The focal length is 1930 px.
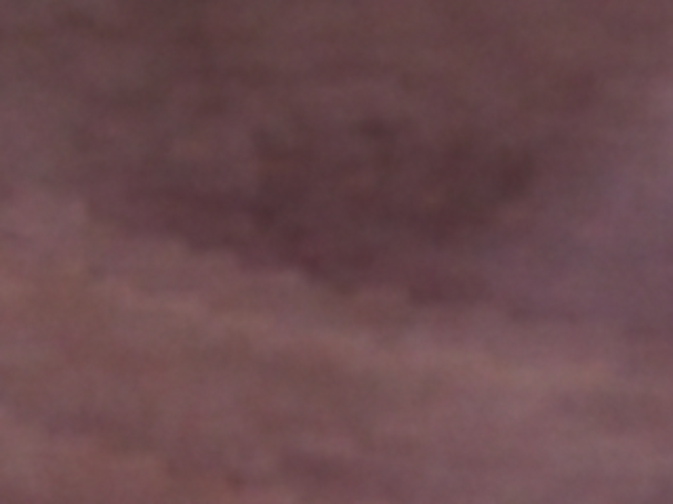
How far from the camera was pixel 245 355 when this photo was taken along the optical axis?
0.137 meters

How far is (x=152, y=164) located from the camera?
0.447ft

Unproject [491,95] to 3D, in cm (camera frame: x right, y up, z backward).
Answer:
(1.1, 1.1, -13.6)

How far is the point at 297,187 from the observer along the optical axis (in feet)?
0.445

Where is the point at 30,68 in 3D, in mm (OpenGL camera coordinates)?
(-21, 13, -137)

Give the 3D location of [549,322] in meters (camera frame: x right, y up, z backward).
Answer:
(0.015, -0.005, -0.135)

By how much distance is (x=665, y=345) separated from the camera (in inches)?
5.29

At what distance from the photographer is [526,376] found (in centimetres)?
13.5

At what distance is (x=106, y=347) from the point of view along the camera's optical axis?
0.450 ft

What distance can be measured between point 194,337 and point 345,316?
0.035 ft

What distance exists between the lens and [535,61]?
5.35 inches

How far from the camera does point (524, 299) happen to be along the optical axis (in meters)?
0.135

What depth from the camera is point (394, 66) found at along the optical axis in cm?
13.6
